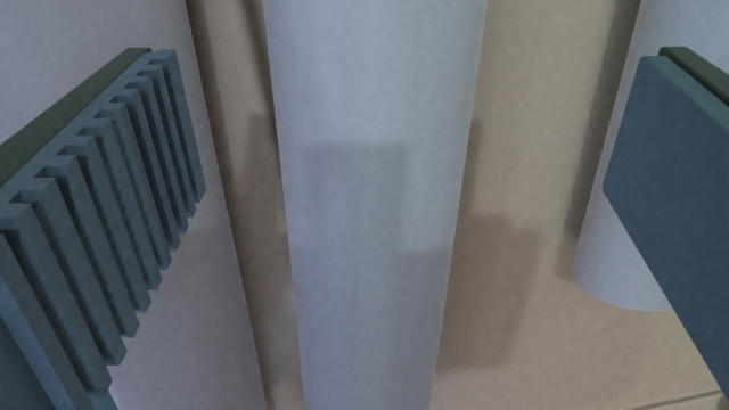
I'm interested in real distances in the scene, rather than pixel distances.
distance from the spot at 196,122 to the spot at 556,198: 5.8 inches.
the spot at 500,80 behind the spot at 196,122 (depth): 1.5 inches.
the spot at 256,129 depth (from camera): 7.0 inches.
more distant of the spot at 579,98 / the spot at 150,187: The spot at 579,98.
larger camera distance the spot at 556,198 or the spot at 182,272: The spot at 556,198.
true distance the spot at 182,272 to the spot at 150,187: 3.9 inches.
